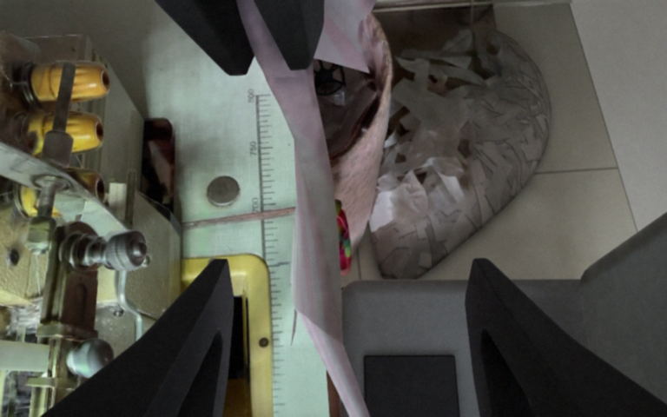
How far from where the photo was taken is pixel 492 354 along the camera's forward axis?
0.384 ft

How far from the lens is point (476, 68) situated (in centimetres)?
128.7

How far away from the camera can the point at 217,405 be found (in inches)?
4.56

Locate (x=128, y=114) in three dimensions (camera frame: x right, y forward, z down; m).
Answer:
(-0.151, 0.430, -0.069)

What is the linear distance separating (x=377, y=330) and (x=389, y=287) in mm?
79

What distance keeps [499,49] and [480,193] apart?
0.35 meters

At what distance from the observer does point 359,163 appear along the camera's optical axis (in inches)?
29.42

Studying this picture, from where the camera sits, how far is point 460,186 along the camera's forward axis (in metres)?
1.17

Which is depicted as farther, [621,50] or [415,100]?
[621,50]

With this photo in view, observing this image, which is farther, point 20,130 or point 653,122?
point 653,122

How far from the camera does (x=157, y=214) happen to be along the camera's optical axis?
39.1 cm

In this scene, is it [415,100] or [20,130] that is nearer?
[20,130]

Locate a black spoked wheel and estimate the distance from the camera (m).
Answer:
(336, 90), 0.756 m

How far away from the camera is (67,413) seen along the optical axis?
7.5 cm

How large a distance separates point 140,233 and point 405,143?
1.04 m

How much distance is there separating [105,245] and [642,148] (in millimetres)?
1392

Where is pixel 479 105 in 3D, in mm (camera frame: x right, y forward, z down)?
(306, 1229, -216)

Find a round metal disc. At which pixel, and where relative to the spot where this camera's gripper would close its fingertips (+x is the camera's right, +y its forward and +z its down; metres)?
(221, 194), offset (-0.092, 0.332, -0.027)

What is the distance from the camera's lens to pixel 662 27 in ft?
4.83
